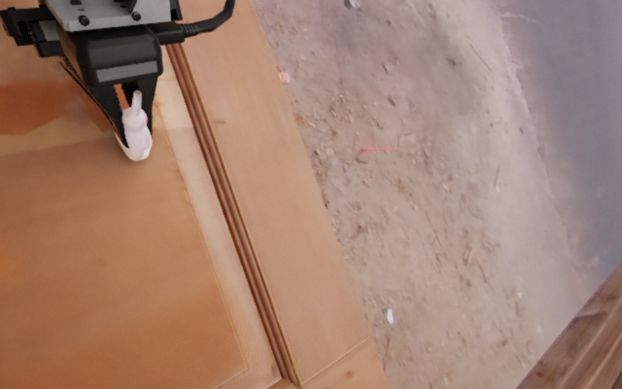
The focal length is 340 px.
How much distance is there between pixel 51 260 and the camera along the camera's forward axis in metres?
0.257

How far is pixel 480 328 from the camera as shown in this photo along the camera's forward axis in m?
1.689

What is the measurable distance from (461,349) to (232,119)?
168.1cm

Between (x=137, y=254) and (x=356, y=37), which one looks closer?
(x=137, y=254)

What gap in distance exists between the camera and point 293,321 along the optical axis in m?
0.336

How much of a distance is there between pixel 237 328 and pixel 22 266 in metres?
0.174

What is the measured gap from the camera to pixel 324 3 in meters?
1.589

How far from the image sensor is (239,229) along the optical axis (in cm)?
33.2

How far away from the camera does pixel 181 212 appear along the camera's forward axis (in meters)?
0.310

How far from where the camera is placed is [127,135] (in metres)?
0.259

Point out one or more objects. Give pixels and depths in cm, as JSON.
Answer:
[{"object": "small white glue bottle", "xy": [142, 150], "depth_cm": 27.3}]

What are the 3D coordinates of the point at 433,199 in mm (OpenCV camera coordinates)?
(618, 27, 1706)

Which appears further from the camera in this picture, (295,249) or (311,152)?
(311,152)

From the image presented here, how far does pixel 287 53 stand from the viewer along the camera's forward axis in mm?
1414

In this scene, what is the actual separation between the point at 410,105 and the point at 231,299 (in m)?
1.658

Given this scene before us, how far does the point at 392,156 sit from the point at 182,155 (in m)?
1.401

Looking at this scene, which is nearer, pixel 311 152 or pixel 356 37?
pixel 311 152

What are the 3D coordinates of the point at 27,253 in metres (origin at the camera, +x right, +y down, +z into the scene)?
(-0.210, 0.044, 0.251)
